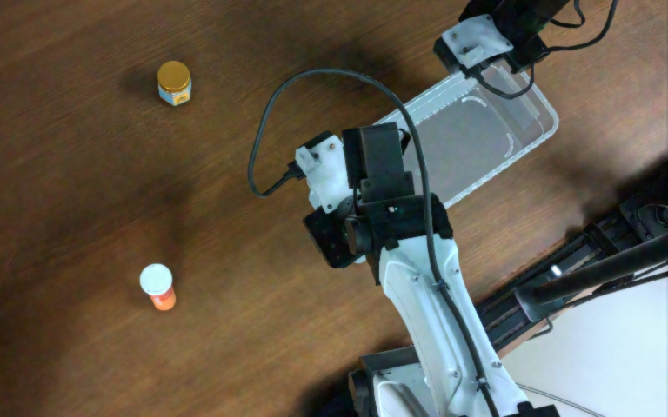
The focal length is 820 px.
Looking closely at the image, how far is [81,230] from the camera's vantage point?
3.342 feet

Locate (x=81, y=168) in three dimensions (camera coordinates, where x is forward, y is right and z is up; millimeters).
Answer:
(1040, -320, 51)

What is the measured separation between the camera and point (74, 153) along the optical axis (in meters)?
1.04

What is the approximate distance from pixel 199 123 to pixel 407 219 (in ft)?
1.48

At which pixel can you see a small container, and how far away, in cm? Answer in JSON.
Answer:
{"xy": [182, 95], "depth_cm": 105.8}

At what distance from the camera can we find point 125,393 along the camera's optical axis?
973 millimetres

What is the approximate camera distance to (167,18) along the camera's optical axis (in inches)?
43.75

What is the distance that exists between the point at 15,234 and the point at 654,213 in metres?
0.81

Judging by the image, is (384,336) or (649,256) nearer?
(649,256)

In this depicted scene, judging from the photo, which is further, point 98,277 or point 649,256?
point 98,277

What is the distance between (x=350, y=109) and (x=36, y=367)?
1.685 feet

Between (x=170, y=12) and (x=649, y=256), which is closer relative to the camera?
(x=649, y=256)

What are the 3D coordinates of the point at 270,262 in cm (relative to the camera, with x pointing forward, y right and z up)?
(103.8, -8.1, -6.9)

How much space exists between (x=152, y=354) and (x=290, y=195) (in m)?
0.27

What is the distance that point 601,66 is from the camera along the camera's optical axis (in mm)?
1178

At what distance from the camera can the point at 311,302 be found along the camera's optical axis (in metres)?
1.03

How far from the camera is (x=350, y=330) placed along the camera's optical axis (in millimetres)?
1028

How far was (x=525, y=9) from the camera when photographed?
3.060 ft
